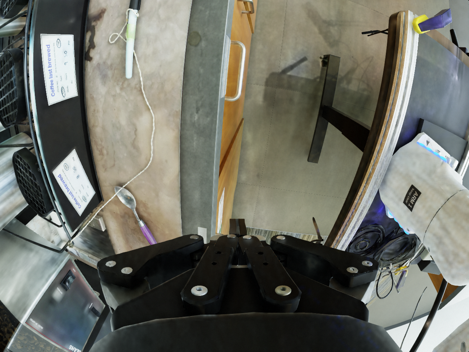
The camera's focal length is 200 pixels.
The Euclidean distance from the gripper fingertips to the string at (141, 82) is 0.208 m.
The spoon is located 0.238 m from the end effector's fingertips.
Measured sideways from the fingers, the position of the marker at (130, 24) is 0.127 m to the left.
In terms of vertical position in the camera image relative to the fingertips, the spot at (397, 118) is further up.
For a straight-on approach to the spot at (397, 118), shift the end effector 0.255 m to the right and 0.125 m up.
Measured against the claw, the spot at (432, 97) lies right.
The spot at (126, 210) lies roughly 0.261 m from the fingertips.
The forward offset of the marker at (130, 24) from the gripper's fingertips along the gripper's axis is 0.038 m.
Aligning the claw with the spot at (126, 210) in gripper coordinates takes 0.197 m to the left and 0.036 m down.
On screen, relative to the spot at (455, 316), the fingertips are higher.
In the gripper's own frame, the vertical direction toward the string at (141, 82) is up.
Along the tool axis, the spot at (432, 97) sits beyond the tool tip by 0.085 m.
